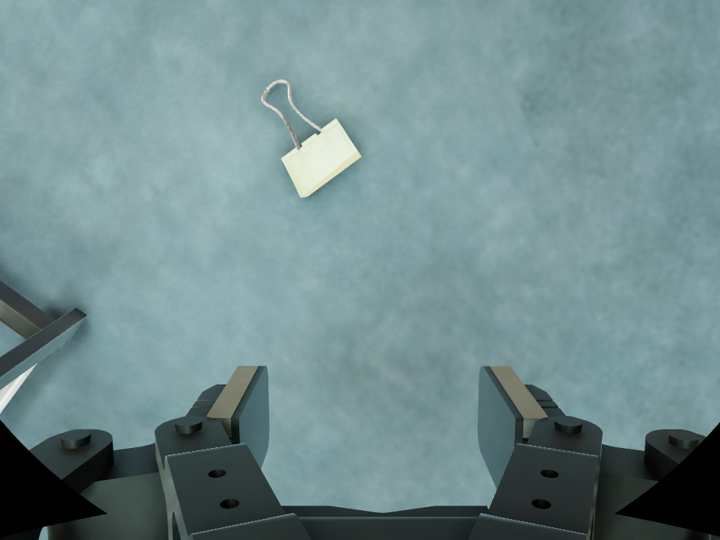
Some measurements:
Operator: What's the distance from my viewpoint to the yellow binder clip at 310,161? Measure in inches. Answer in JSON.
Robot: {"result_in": 12.6}
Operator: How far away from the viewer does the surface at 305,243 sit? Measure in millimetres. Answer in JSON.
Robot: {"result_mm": 335}
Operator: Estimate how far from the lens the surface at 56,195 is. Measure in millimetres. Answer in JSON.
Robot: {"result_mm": 331}
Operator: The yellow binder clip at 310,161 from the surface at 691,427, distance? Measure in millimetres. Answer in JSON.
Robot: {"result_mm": 241}
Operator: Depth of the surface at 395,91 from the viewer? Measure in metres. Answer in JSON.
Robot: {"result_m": 0.322}
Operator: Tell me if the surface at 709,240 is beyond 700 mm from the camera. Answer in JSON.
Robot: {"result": false}
